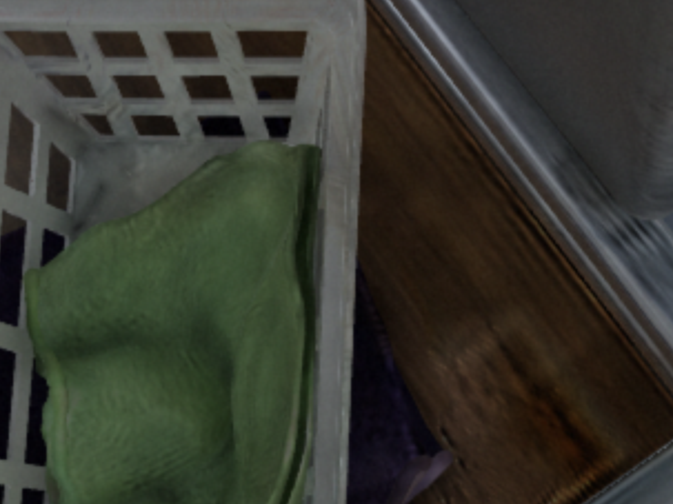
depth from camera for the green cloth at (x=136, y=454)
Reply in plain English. Its depth is about 380 millimeters.
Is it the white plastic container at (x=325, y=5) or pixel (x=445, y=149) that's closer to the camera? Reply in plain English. The closer one is the white plastic container at (x=325, y=5).
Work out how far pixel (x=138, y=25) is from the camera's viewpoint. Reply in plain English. Roughly 370 millimeters.
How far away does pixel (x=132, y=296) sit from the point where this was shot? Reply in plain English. 396 millimeters from the camera.
